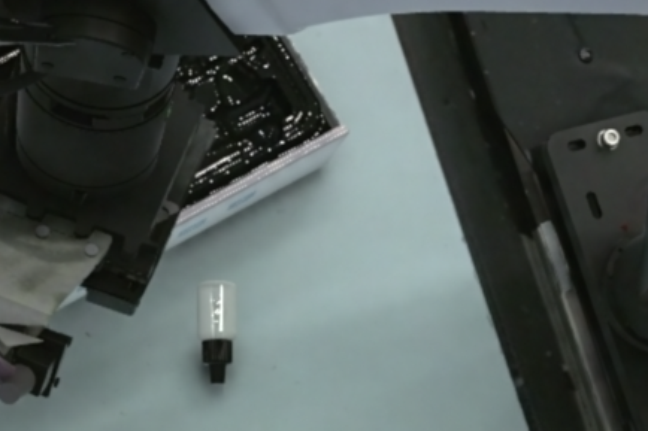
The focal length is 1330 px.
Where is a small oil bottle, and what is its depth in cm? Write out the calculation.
Location: (223, 300)
Opposite edges: (217, 280), (217, 338)
Span in the image = 338 − 280 = 58 px
Actual span ≈ 3.1 cm
Distance = focal length × actual span / span in the image = 1330 × 3.1 / 58 = 71.1 cm
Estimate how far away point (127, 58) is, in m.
0.381
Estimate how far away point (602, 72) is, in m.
0.775
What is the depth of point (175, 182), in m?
0.561
